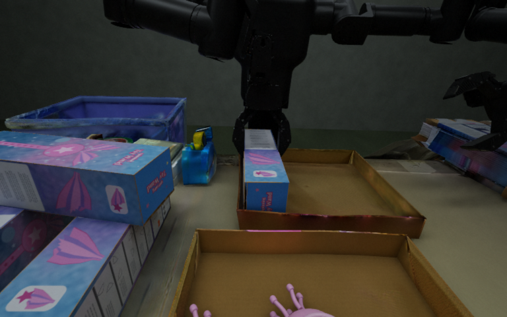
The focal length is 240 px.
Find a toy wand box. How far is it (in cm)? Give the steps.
Location: (261, 196)
Endpoints: (242, 170), (285, 170)
Apparent size = 285 − 242 = 43 px
Real size ≈ 8.7 cm
Depth = focal length × real size ÷ apparent size = 240 × 8.7 ÷ 43 = 48.6 cm
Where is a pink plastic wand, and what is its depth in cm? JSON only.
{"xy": [297, 314], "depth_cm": 28.5}
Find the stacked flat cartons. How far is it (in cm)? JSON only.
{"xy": [463, 128], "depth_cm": 83.2}
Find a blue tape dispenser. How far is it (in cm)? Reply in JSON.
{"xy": [202, 148], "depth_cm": 63.2}
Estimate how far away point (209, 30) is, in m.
0.464
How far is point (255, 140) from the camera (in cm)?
64.2
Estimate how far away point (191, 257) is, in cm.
36.1
